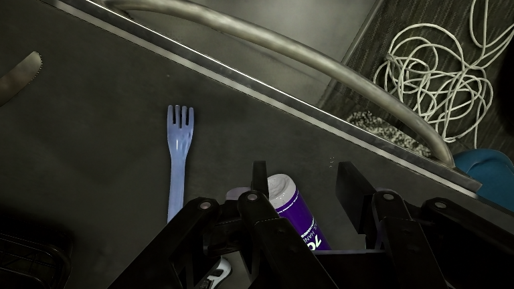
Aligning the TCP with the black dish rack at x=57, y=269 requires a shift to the left.
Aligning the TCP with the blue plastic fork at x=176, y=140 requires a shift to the left.
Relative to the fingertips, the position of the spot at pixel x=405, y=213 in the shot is lower.
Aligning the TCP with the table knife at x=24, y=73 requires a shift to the left.
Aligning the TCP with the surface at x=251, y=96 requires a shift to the left.
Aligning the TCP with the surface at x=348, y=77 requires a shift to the right.
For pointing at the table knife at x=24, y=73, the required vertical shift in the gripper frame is up.
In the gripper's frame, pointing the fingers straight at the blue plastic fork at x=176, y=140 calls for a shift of 104 mm left and 32 mm down.
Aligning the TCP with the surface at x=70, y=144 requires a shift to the left.
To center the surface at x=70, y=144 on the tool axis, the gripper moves 211 mm left and 32 mm down.
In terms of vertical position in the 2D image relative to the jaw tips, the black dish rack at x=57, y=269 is further down.
